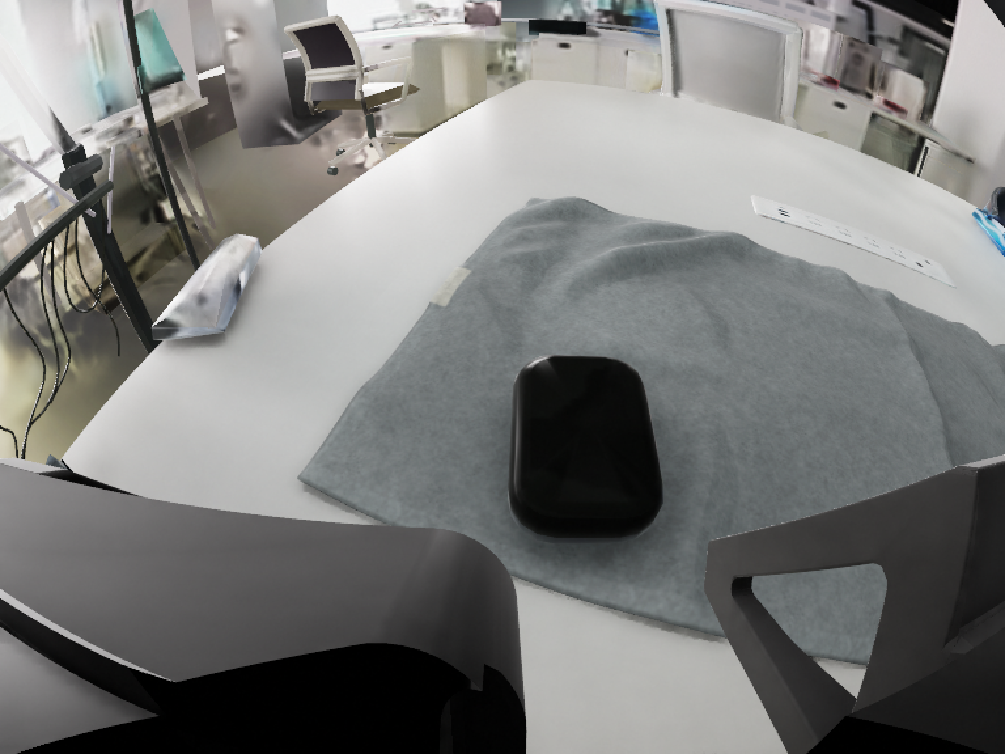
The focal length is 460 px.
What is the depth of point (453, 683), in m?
0.01
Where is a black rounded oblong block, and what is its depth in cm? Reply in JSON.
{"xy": [590, 494], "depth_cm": 17.0}
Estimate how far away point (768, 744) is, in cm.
12.1
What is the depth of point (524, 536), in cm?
19.1
